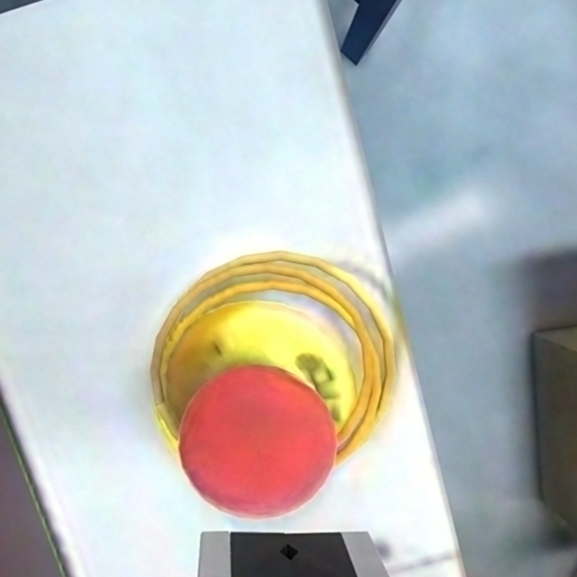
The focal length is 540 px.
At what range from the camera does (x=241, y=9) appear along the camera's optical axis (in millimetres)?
160

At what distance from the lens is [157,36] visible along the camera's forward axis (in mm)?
159

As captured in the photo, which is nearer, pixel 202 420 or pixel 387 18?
pixel 202 420

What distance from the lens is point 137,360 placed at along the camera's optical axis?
0.562 ft

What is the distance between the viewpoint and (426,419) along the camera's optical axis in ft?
0.606

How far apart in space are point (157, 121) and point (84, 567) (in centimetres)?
15.2

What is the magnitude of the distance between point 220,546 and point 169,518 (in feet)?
0.344

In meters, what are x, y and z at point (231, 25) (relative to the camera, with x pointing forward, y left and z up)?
(0.161, 0.018, 0.077)

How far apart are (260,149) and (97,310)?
0.235 ft

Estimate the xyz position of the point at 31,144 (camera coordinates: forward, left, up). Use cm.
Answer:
(15.8, 7.8, 4.4)

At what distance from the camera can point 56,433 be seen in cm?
17.2

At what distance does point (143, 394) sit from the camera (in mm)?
173

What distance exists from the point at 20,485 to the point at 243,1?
16.8 centimetres

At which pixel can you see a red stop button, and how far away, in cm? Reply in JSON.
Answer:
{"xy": [245, 419], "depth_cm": 14.1}

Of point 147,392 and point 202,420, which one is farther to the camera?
point 147,392

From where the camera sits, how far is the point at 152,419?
0.175 metres

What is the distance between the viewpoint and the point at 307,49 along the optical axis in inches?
6.47

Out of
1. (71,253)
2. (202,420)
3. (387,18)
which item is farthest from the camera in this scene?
(387,18)
